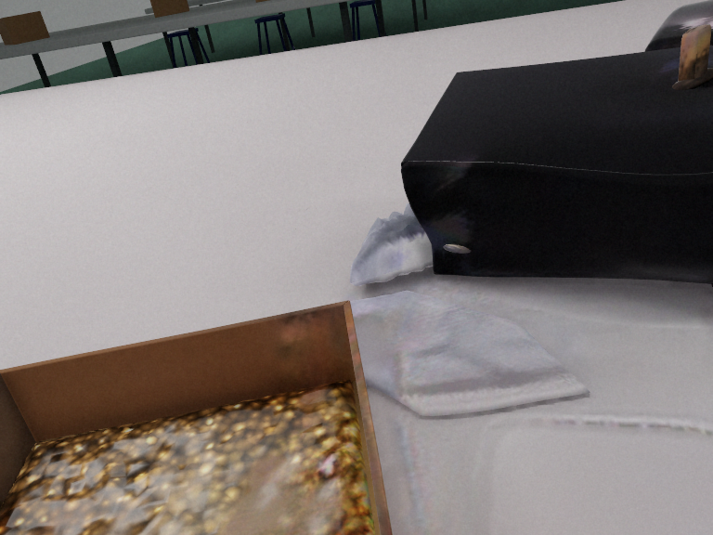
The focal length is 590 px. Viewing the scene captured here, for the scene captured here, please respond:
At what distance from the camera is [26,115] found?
112.4 centimetres

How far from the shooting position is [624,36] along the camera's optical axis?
847 mm

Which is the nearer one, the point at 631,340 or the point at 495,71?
the point at 631,340

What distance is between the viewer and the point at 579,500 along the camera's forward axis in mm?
191

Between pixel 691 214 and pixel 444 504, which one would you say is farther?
pixel 691 214

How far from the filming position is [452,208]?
0.957 feet

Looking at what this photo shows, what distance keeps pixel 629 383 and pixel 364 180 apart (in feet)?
0.988

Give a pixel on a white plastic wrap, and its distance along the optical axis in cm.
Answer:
(476, 361), 25.2 cm

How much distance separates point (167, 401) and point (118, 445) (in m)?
0.025

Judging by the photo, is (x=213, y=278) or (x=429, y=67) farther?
(x=429, y=67)

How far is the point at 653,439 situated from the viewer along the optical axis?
207 millimetres

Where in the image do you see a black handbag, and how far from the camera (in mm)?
[611, 165], 250 mm

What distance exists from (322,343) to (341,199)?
0.765 feet

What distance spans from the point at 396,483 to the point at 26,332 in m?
0.258

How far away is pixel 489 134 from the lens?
29.6 cm

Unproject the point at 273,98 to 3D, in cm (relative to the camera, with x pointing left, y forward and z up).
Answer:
(12.1, 86.8, 24.6)

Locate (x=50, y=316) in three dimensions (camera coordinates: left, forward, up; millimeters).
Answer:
(189, 368, -30)

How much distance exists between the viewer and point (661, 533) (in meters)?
0.176

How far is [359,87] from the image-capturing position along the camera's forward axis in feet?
2.744
